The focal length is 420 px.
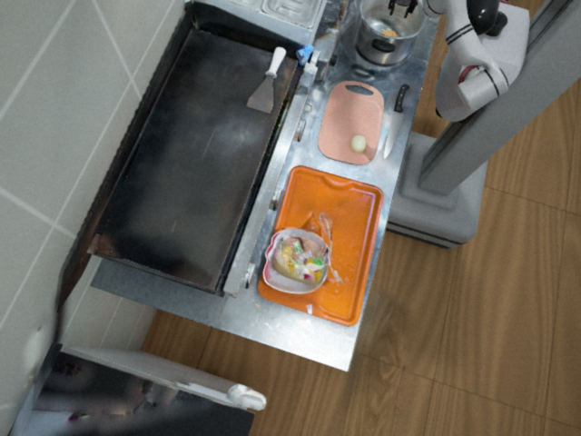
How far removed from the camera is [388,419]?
2.017m

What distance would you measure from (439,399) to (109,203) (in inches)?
70.59

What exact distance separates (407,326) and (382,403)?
1.306 ft

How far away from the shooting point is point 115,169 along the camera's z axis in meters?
1.152

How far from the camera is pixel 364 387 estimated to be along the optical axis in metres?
2.057

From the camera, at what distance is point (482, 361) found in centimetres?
212.8

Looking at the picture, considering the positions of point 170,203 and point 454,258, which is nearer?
point 170,203

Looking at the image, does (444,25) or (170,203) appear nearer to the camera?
(170,203)

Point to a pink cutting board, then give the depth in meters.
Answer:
(364, 116), 1.557 meters

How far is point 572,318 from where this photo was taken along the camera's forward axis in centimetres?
222.7

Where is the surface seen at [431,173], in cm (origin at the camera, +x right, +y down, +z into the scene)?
(63.4, -20.2, 187.1)

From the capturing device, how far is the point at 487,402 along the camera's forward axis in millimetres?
2068

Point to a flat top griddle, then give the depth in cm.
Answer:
[198, 218], 116.4 cm

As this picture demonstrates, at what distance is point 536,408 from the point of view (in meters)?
2.073

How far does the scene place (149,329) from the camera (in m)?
2.083

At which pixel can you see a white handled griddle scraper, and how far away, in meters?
(265, 99), 1.290 meters

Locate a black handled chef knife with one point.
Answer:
(388, 147)

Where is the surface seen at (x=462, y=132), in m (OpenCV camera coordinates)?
(0.651, -0.325, 1.577)

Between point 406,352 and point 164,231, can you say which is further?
point 406,352

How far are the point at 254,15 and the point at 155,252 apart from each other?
2.647ft

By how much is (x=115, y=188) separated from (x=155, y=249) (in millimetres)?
222
